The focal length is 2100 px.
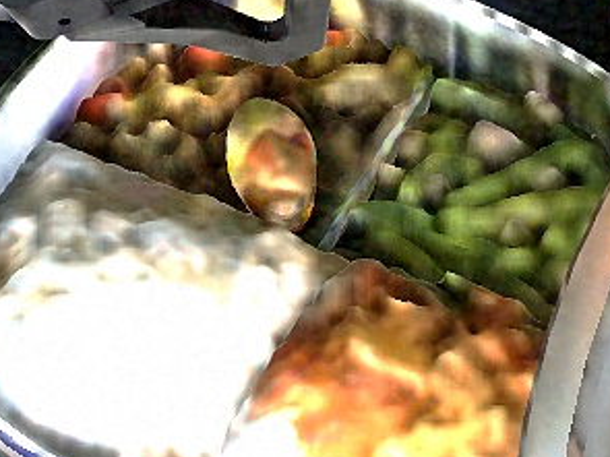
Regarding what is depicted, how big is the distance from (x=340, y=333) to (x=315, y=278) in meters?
0.023

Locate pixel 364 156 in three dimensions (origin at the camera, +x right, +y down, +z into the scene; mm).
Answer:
(16, -19, 549)

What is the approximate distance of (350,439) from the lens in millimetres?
479

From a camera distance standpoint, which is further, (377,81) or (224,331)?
(377,81)

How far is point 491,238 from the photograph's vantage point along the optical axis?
531mm

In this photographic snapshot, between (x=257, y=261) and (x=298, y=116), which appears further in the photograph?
(x=298, y=116)

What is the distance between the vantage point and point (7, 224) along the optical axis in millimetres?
523

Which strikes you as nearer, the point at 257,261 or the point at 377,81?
the point at 257,261

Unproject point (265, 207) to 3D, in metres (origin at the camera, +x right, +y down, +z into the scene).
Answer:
(-0.010, -0.005, 0.526)

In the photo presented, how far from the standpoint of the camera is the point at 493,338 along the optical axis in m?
0.497

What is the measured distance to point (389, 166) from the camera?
54.5 cm

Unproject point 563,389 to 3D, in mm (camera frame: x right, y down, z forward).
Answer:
(33, 21, 272)

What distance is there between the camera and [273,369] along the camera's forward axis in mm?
492

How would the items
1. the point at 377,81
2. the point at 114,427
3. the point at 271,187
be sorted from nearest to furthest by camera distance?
1. the point at 114,427
2. the point at 271,187
3. the point at 377,81

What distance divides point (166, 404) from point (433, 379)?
62 mm

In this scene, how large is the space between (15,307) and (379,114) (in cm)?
11.7

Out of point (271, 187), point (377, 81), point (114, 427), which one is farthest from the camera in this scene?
point (377, 81)

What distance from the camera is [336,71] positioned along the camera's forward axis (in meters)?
0.562

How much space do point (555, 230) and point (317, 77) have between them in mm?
81

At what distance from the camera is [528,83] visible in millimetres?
561

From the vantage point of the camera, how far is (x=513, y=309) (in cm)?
50.7

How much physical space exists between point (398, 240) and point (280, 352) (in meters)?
0.050

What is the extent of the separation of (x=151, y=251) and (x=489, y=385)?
8.7 centimetres
